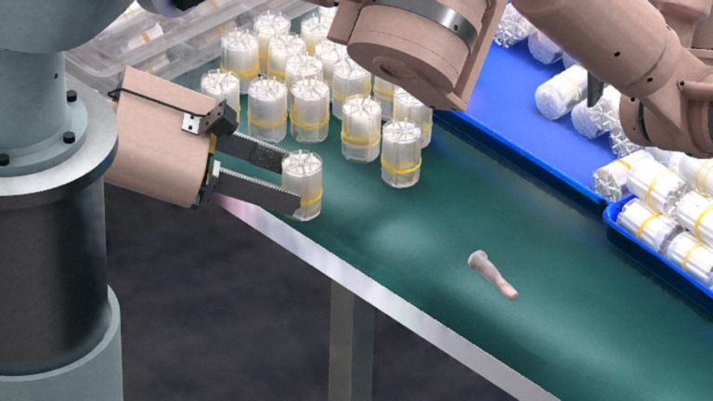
I'm wondering how far the surface at (103, 125) is from the blue tray at (641, 256).
A. 0.9 feet
B. 1.9 feet
-> B.
I'm wondering how far the surface at (293, 281) is from the surface at (550, 175).
A. 3.6 feet
B. 0.5 feet
C. 0.9 feet
D. 1.8 feet
-> A.
I'm wondering how far the surface at (311, 135) is from the surface at (425, 367).
A. 3.0 feet
B. 1.4 feet
-> A.
